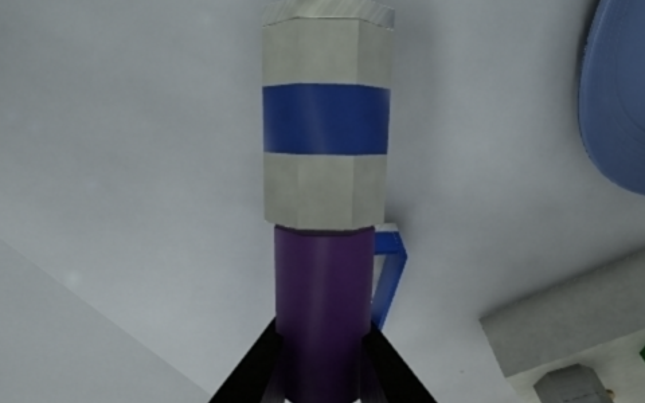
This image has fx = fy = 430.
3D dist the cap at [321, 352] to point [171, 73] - 0.11 metres.
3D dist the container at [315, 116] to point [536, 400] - 0.31 metres.
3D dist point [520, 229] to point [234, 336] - 0.19 metres.
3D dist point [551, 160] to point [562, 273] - 0.11 metres.
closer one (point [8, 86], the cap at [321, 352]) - The cap at [321, 352].
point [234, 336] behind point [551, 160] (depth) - 0.07 metres.
